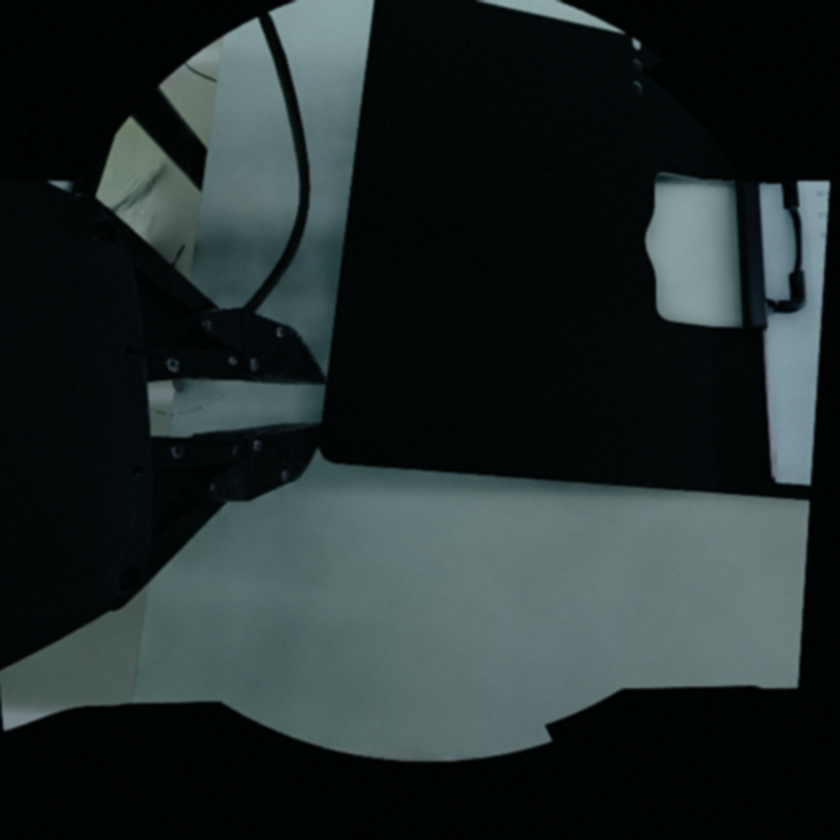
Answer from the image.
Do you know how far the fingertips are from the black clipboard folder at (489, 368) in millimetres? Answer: 109 mm
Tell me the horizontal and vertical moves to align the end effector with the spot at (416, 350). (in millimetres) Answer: right: 62 mm / up: 31 mm
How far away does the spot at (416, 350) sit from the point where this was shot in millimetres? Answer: 198 mm
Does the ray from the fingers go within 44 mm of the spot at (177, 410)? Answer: no
